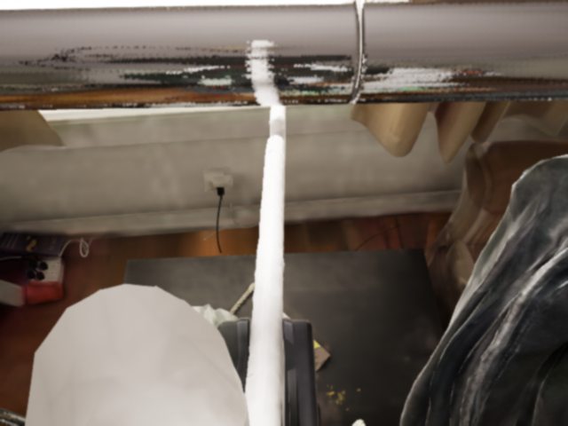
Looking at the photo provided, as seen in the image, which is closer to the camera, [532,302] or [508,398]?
[532,302]

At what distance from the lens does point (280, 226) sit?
0.438ft

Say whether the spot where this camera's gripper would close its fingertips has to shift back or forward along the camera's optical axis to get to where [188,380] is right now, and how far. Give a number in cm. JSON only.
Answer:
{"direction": "back", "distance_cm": 8.8}

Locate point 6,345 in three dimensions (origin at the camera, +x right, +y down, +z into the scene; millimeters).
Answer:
(-1015, 486, 1702)

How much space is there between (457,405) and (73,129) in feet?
3.977

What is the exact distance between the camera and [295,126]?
140.1cm

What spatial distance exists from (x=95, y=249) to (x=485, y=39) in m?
2.003

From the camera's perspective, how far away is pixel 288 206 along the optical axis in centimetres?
186.6

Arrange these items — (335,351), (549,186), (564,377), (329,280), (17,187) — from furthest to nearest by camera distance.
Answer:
(17,187) → (329,280) → (335,351) → (564,377) → (549,186)

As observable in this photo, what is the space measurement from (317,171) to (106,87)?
1.642 meters

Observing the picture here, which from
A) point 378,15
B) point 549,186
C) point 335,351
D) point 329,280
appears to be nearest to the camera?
point 378,15

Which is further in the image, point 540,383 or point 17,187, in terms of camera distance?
point 17,187

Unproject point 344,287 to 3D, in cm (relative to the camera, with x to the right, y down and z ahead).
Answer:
(17.6, 21.7, 134.5)

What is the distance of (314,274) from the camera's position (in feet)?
4.484

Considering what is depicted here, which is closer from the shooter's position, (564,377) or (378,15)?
(378,15)

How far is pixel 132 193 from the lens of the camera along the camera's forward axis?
5.706 ft

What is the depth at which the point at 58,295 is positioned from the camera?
178.0 centimetres

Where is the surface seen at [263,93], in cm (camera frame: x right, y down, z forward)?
(-0.5, -2.7, 10.4)

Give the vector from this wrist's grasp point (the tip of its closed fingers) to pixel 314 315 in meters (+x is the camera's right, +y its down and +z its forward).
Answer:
(0.089, 0.255, 1.189)

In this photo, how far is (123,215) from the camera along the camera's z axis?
6.008ft

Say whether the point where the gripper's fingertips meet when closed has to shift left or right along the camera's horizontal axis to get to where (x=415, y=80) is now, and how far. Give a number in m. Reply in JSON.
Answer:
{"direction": "right", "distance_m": 0.033}

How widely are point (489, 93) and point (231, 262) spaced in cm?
130.8

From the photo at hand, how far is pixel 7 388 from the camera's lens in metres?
1.622

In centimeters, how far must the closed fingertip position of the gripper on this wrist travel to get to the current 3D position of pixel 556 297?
32.6

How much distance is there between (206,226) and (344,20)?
1874 millimetres

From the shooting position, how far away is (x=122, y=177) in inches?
64.97

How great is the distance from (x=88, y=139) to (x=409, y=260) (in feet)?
3.346
